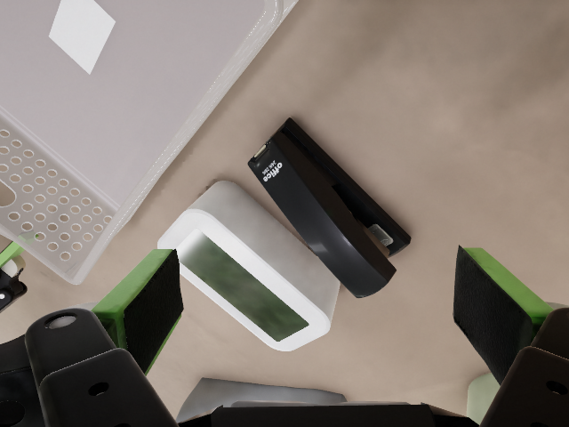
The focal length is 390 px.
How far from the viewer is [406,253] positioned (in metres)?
0.280

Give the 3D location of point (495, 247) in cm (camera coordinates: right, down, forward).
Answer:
(14.1, 2.3, 25.2)

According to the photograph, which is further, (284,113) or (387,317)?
(387,317)

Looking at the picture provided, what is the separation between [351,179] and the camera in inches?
10.19

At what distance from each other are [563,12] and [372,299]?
0.227 m

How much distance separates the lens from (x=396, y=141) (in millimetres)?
236

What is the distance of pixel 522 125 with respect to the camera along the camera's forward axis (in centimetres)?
20.5

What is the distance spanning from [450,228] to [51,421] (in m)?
0.250

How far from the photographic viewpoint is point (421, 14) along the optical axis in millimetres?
194

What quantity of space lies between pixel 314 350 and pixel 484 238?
208 millimetres

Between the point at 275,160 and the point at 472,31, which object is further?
the point at 275,160

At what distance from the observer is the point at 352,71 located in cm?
22.2

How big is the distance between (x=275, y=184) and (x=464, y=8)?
0.445 ft

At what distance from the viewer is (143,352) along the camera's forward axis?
0.308ft

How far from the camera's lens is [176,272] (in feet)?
0.386

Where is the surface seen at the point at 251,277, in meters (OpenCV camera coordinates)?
(-0.024, 0.046, 0.284)

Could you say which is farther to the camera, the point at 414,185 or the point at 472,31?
the point at 414,185
